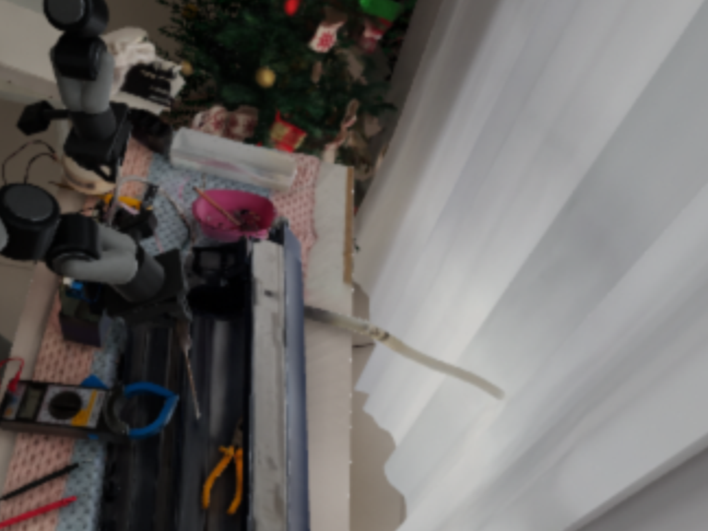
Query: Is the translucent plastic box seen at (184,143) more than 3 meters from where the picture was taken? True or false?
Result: False.
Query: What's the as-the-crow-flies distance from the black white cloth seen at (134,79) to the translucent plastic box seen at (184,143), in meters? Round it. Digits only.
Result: 0.27
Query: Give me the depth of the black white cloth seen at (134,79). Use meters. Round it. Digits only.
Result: 1.52
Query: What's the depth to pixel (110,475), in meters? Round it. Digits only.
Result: 1.01
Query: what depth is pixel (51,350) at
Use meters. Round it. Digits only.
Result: 1.11
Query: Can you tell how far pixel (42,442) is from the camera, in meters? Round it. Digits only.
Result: 1.03
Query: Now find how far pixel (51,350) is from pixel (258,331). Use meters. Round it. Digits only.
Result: 0.32
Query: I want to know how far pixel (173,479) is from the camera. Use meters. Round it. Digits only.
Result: 1.03
